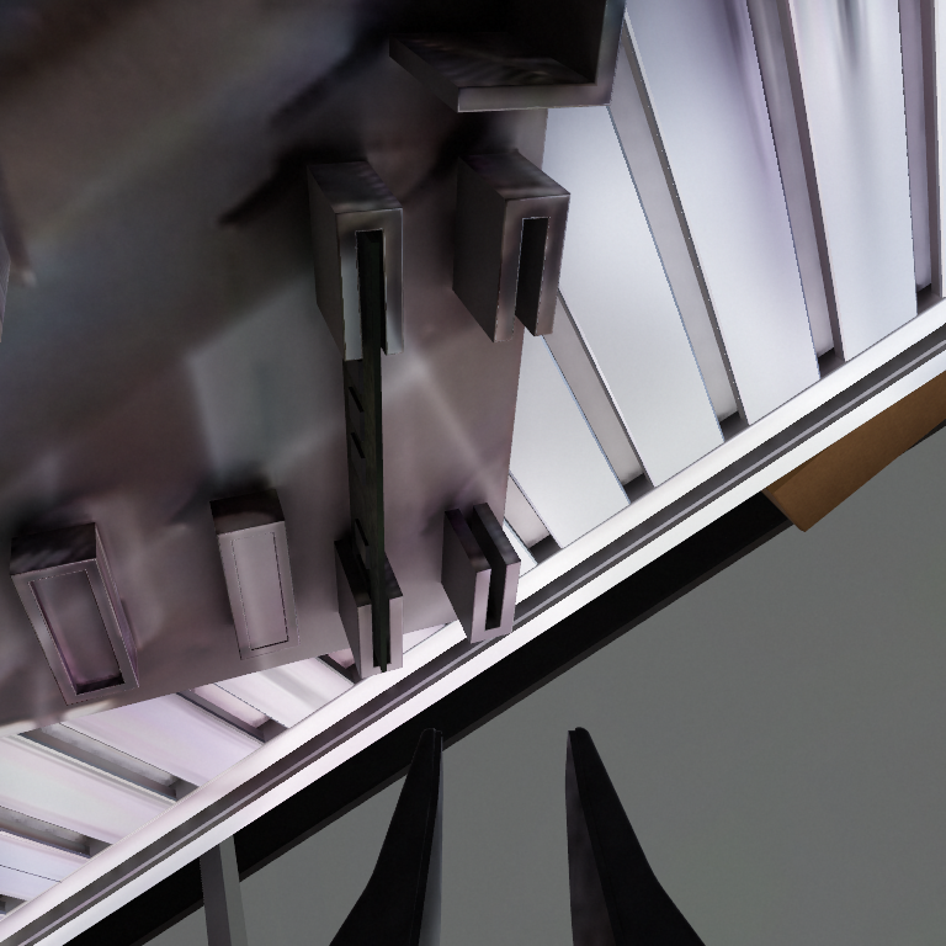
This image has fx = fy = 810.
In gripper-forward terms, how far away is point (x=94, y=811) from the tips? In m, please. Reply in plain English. 0.120 metres ahead.
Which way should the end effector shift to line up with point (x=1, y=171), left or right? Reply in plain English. Confirmed: left.
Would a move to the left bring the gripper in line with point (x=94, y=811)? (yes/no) yes
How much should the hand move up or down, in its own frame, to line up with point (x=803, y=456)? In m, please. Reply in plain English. Move the gripper 0.023 metres down.
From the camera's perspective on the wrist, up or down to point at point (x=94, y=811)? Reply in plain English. Nudge it down.
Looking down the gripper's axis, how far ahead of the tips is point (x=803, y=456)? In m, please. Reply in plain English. Point (x=803, y=456): 0.191 metres.
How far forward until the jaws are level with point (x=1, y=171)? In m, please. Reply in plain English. Roughly 0.064 metres.
